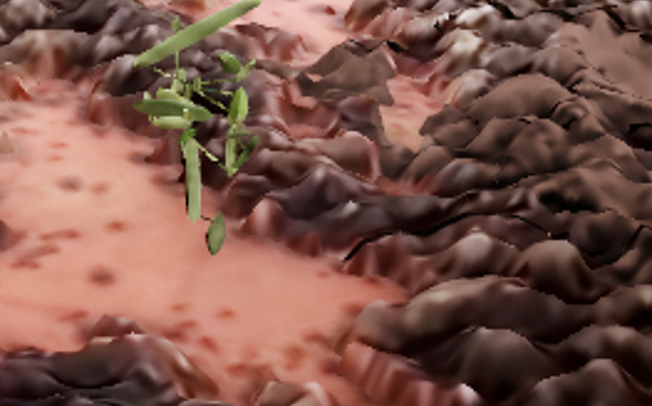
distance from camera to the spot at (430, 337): 216 millimeters
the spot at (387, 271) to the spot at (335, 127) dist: 52 millimeters
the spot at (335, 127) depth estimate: 284 millimeters
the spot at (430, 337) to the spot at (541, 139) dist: 59 millimeters
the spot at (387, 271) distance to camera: 239 millimeters
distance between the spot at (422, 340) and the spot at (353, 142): 62 millimeters
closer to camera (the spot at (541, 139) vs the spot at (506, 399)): the spot at (506, 399)
